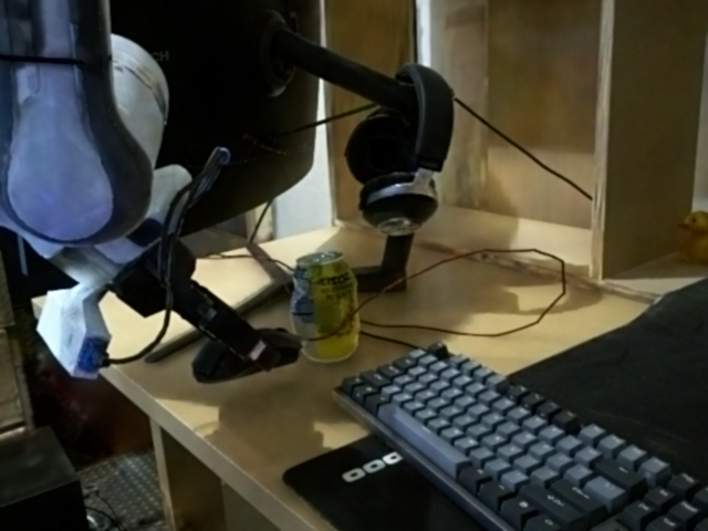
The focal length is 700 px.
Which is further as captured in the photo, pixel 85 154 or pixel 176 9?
pixel 176 9

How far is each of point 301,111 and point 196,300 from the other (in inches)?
21.26

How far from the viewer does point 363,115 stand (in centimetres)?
140.9

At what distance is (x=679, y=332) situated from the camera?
806 millimetres

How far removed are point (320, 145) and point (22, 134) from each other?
1493 mm

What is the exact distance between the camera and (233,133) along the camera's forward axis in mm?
909

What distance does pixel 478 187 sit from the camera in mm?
1470

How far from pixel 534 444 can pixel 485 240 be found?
67.6cm

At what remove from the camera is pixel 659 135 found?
980 mm

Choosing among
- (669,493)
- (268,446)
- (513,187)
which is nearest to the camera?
(669,493)

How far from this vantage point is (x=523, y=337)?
0.828 m

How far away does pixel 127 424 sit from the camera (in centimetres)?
208.5

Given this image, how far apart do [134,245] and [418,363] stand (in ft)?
0.980

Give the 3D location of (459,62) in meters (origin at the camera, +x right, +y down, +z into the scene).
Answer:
(0.216, -0.414, 1.438)

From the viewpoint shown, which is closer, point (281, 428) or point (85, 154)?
point (85, 154)

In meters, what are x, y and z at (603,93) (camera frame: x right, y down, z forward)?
(0.317, -0.219, 0.896)

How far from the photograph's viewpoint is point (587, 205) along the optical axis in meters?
1.220
